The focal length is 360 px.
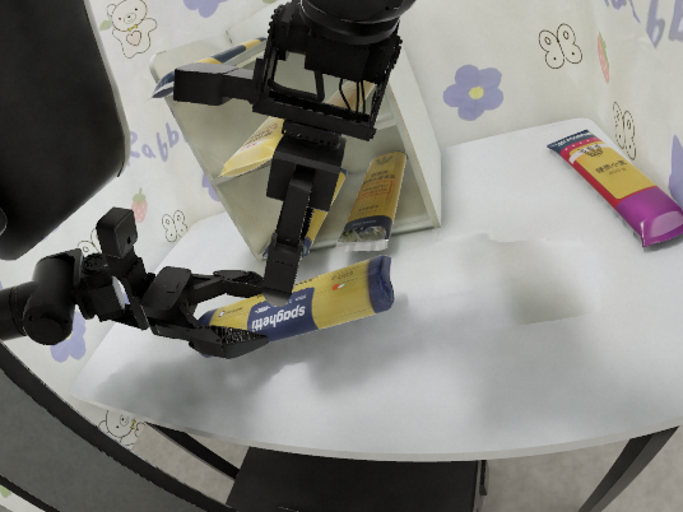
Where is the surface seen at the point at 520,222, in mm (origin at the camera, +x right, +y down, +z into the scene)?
(238, -43, 444)

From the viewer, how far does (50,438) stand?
19.2 centimetres

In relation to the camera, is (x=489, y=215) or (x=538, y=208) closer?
(x=538, y=208)

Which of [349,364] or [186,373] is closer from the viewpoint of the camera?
[349,364]

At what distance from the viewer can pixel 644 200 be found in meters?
0.33

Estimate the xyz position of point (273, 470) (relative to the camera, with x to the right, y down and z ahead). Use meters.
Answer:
(-0.162, 0.524, 0.773)

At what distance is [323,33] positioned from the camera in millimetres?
208

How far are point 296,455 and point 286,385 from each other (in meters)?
0.52

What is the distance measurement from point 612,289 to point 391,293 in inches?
9.27

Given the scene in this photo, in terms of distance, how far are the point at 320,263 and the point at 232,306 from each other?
16.2 centimetres

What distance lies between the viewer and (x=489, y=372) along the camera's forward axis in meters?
0.31

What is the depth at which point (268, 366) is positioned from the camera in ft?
1.42

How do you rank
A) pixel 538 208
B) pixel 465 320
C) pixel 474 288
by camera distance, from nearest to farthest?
pixel 465 320 < pixel 474 288 < pixel 538 208

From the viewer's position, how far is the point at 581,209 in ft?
1.34

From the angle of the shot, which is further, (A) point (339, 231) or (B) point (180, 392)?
(A) point (339, 231)

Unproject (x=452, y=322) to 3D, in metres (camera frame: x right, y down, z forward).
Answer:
(0.119, 0.071, 0.372)

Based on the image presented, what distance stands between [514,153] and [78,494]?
2.461ft

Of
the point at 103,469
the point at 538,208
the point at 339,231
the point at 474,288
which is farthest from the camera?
the point at 339,231

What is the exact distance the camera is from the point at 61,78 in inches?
7.39

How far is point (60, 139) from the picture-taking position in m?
0.20

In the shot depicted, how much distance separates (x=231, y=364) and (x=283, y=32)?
402 mm

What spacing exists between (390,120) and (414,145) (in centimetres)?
4.9

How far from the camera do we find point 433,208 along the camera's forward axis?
493 millimetres
